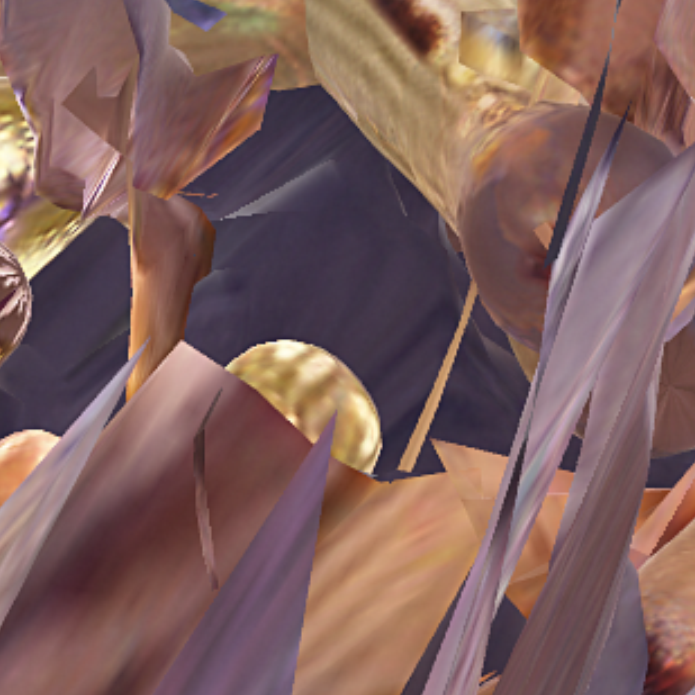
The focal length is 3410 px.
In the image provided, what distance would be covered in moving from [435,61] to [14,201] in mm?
115

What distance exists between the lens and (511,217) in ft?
2.622

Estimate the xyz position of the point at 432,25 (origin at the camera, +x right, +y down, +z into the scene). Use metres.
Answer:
(0.022, -0.083, 0.881)

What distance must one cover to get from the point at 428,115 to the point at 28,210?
10.8 cm

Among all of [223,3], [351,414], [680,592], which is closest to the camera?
[680,592]

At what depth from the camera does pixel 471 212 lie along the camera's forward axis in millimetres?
813

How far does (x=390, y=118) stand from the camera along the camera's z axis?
0.881m

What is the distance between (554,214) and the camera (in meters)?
0.795

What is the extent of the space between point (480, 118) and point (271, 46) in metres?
0.110

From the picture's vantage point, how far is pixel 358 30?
902 millimetres

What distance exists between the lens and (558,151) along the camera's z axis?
80.1cm

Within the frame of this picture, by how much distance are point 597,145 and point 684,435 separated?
101mm

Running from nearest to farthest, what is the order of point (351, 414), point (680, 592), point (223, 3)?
point (680, 592), point (351, 414), point (223, 3)

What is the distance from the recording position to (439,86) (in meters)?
0.865

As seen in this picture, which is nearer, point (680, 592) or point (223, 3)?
point (680, 592)

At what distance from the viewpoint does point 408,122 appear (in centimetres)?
87.1

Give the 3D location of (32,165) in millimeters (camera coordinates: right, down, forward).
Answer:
(-81, -47, 881)

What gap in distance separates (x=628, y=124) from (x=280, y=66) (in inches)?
5.94

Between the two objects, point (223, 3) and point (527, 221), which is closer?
point (527, 221)

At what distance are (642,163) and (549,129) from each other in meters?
0.024

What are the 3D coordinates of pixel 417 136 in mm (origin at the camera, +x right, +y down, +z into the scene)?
(18, -54, 866)

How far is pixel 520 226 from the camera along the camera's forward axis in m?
0.798
